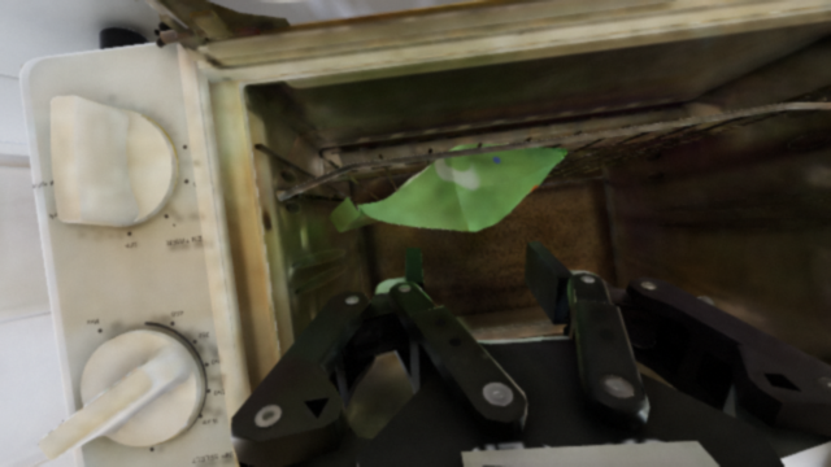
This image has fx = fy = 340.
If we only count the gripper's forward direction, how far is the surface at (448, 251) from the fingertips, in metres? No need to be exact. About 0.15 m
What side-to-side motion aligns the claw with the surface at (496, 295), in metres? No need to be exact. Right: 0.06 m
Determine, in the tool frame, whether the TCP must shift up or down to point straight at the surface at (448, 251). Down
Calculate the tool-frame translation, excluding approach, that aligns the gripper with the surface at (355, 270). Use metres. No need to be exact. Left: 0.08 m / down: 0.06 m
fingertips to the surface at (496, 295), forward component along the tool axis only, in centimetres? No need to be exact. About 14 cm
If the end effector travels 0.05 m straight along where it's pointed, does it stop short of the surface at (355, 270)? Yes
